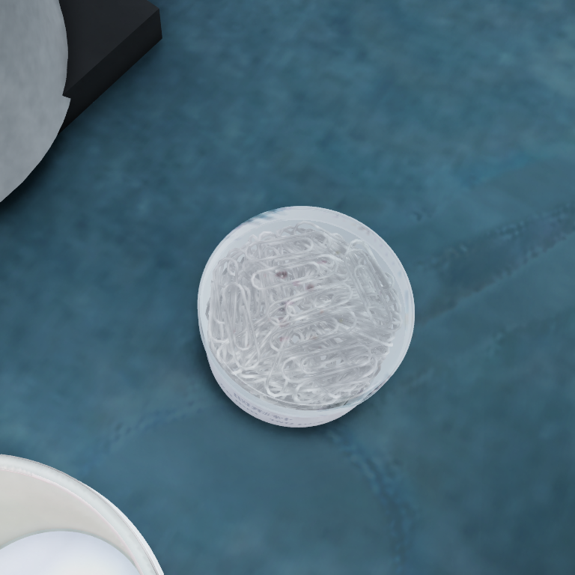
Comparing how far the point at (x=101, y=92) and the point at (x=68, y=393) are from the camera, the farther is the point at (x=101, y=92).
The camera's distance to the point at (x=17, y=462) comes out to 12 cm.
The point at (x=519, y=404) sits 23 cm from the camera.
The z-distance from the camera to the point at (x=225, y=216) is 25 cm.
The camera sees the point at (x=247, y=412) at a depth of 22 cm.
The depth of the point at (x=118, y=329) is 23 cm.
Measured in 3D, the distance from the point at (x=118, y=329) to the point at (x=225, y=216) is 5 cm.
